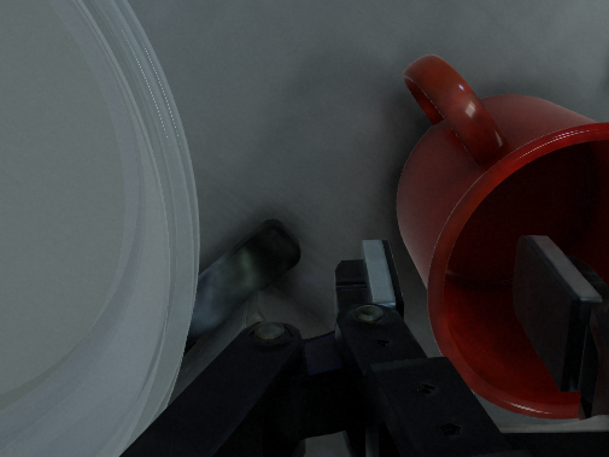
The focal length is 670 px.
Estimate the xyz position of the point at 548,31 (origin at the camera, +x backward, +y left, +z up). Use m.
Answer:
(-0.239, -0.088, 0.071)

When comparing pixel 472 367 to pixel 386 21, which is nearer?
pixel 472 367

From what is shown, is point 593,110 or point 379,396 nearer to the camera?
point 379,396

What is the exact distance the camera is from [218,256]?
263 millimetres

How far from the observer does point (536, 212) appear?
262 millimetres

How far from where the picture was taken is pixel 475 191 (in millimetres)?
173

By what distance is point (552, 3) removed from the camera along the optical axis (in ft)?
0.773

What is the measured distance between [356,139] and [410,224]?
1.67 inches

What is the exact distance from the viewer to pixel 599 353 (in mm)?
118

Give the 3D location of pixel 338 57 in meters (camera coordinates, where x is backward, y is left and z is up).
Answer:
(-0.238, -0.012, 0.061)

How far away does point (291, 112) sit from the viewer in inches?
9.63

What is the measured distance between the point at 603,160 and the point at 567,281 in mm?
125

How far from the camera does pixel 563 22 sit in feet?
0.782

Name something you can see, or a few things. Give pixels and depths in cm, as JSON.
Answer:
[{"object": "long utensil", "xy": [239, 271], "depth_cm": 25.0}]

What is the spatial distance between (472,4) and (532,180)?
7.1 cm

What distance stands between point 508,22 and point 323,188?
0.295 ft

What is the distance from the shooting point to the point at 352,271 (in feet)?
0.510

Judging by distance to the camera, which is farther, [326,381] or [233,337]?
[233,337]
